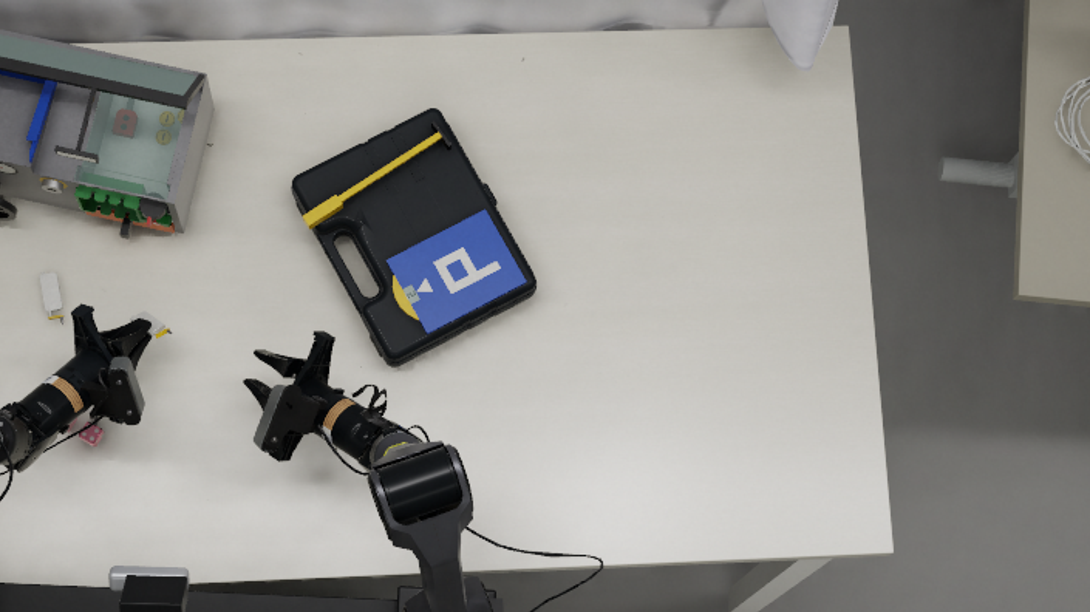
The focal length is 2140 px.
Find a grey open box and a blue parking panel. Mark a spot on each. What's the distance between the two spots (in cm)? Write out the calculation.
Grey open box: pixel (28, 138), depth ≈ 255.0 cm
Blue parking panel: pixel (478, 260), depth ≈ 265.3 cm
Offset in the image plane ≈ 55.0 cm
Depth offset = 265.3 - 255.0 = 10.3 cm
Distance = √(offset in the image plane² + depth offset²) = √(55.0² + 10.3²) = 56.0 cm
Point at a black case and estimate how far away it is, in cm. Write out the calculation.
Position in the image: (402, 197)
Opposite edges: (364, 142), (464, 331)
Size in the image = √((464 - 364)² + (331 - 142)²) = 214 px
True size ≈ 27.1 cm
Distance = focal length × true size / size in the image = 2140 × 27.1 / 214 = 271.0 cm
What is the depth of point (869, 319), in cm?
274.1
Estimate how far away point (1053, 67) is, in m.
2.827
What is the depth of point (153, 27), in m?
2.718
